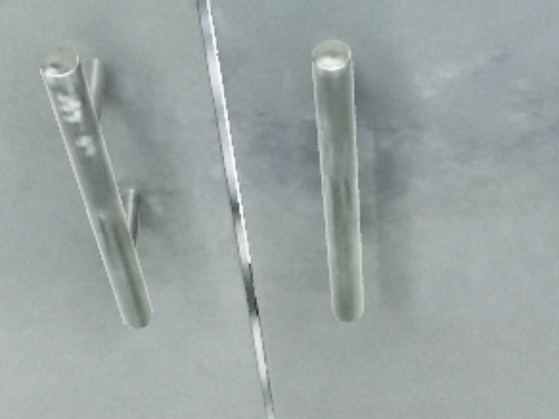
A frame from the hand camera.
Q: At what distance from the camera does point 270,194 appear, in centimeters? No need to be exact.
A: That's 52 cm.
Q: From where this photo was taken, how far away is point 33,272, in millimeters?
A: The camera is 570 mm from point 33,272.
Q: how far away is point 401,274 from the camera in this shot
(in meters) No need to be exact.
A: The depth is 0.57 m.
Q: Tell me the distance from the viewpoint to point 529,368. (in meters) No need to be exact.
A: The camera is 0.64 m from point 529,368.
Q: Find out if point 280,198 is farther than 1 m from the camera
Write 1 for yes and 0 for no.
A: 0
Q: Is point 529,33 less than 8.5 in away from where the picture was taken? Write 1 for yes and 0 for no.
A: 0
